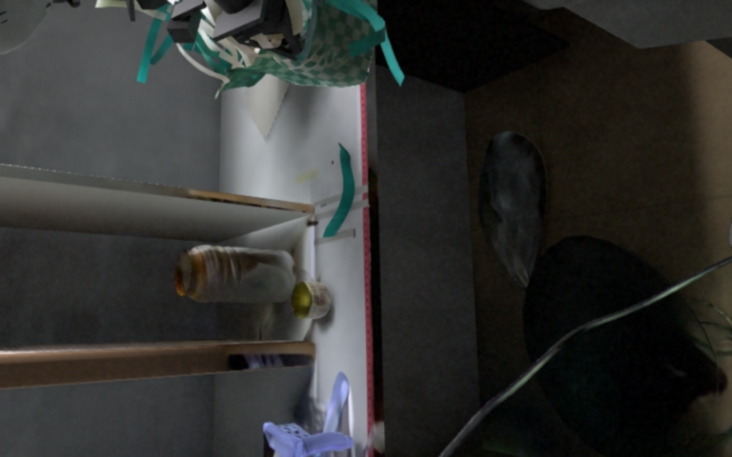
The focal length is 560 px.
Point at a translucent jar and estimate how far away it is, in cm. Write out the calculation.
Pixel: (214, 282)
Edges: (174, 273), (296, 273)
Size in the image = 296 - 174 = 122 px
True size ~ 18.1 cm
Depth = focal length * true size / size in the image = 560 * 18.1 / 122 = 83.1 cm
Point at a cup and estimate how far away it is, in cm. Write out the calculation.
Pixel: (315, 296)
Edges: (311, 281), (311, 318)
Size in the image = 318 - 281 = 37 px
True size ~ 5.2 cm
Depth = focal length * true size / size in the image = 560 * 5.2 / 37 = 78.7 cm
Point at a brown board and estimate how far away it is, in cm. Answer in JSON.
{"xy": [79, 361], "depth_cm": 63.2}
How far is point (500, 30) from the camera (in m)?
1.326
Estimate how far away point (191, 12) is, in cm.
61.2
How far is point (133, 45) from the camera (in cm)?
109.6
